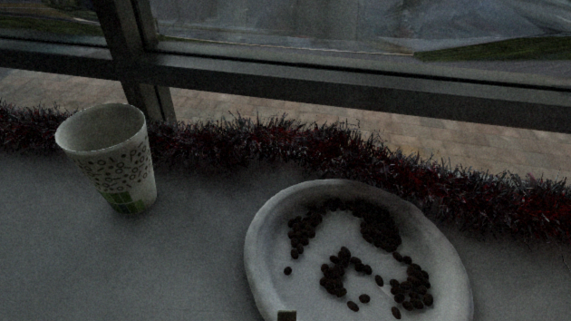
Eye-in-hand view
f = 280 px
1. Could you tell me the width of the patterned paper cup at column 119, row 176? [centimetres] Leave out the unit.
8.1
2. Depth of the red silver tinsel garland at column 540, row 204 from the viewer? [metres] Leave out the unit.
0.326
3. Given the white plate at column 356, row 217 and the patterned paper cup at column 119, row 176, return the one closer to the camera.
patterned paper cup
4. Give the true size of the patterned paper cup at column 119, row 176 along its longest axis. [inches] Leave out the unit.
5.0
